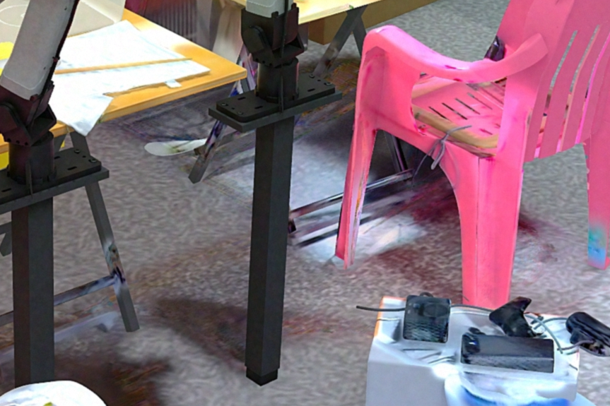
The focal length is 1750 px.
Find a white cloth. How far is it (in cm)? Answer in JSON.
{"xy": [68, 97], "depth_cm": 274.6}
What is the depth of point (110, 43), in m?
2.96
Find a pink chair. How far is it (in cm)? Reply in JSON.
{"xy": [391, 85], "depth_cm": 317.2}
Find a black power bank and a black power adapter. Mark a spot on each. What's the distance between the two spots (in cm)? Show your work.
Black power bank: pixel (516, 350), depth ≈ 268.6 cm
Black power adapter: pixel (418, 317), depth ≈ 272.0 cm
Gap in the image plane ≈ 15.6 cm
Depth gap = 272.0 - 268.6 = 3.4 cm
Total distance = √(gap in the image plane² + depth gap²) = √(15.6² + 3.4²) = 16.0 cm
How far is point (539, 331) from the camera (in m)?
2.78
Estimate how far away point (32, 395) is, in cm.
223.8
